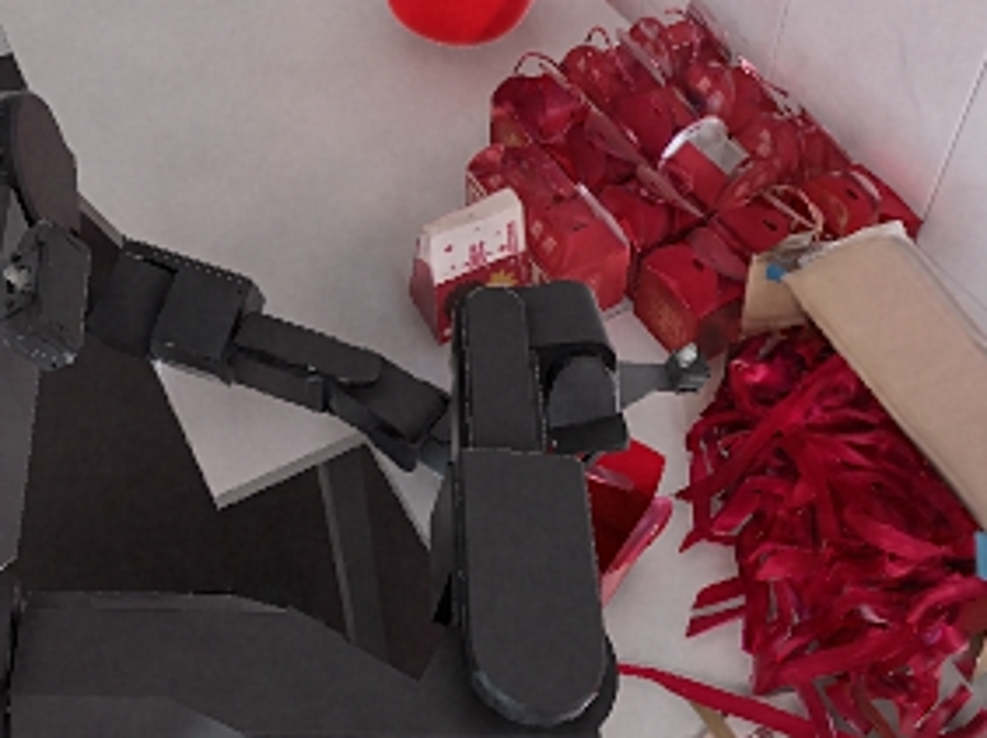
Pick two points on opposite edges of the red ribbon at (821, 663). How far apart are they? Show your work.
Real size ~ 14.0 cm
Opposite edges: (760, 693), (910, 622)
Size in pixels = sqrt((910 - 760)**2 + (693 - 622)**2) = 166 px
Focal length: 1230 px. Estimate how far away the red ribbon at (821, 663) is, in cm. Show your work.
Distance from the camera = focal length * real size / size in pixels = 1230 * 14.0 / 166 = 103.7 cm
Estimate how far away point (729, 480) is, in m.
1.187
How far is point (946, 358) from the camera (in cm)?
103.9
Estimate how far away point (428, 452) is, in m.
1.179
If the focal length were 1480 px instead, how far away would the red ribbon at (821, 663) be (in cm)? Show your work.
Distance from the camera = focal length * real size / size in pixels = 1480 * 14.0 / 166 = 124.8 cm
